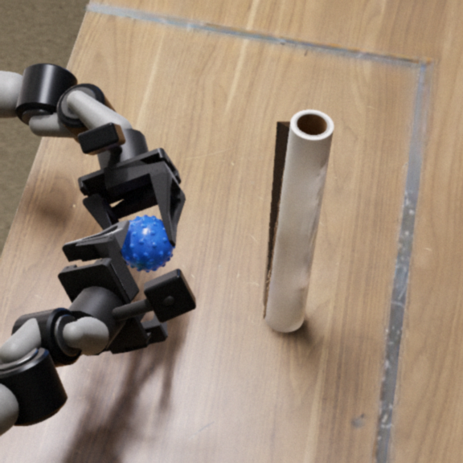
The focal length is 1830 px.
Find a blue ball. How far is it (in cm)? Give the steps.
Location: (149, 241)
Edge pixels: (133, 220), (157, 269)
Apparent size = sqrt((157 - 133)**2 + (269 - 220)**2) = 55 px
Actual size ~ 6.0 cm
Depth = focal length * actual size / apparent size = 1830 * 6.0 / 55 = 199.6 cm
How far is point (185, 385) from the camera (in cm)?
203.7
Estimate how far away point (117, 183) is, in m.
1.997
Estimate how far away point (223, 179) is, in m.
2.264
